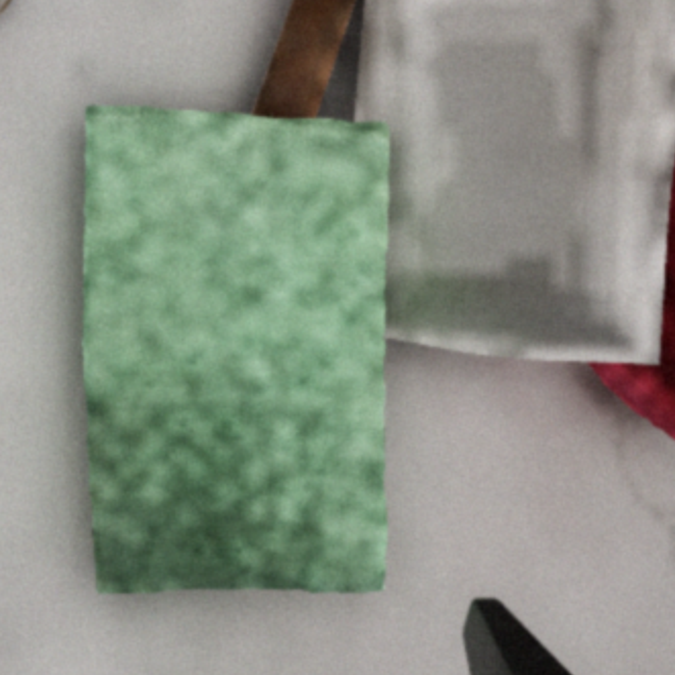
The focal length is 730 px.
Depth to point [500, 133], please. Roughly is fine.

18 centimeters

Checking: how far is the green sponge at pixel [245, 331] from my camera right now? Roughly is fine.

16 centimeters

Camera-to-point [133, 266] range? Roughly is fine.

16 centimeters

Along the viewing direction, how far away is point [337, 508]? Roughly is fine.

17 centimeters

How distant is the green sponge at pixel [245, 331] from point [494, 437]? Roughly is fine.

9 centimeters

